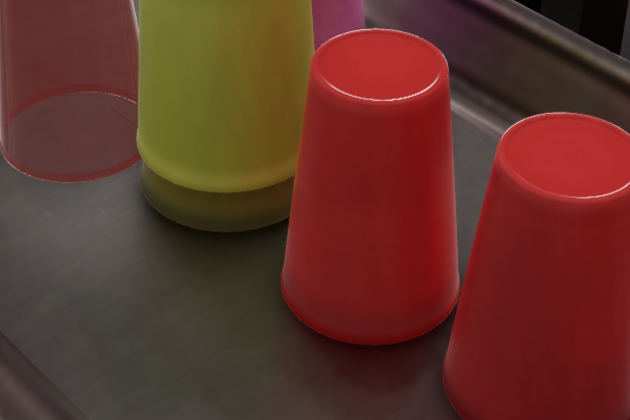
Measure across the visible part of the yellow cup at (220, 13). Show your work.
Actual size ≈ 7.0 cm
Endpoints: (139, 13), (311, 15)
Size in pixels = √((311 − 139)² + (15 − 13)²) = 172 px
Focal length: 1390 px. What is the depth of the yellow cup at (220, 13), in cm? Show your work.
Distance from the camera = focal length × actual size / size in pixels = 1390 × 7.0 / 172 = 56.6 cm
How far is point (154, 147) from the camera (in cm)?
58.6
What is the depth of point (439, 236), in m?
0.53
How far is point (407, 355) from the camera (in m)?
0.54
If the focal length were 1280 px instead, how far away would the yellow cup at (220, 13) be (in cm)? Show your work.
Distance from the camera = focal length × actual size / size in pixels = 1280 × 7.0 / 172 = 52.1 cm
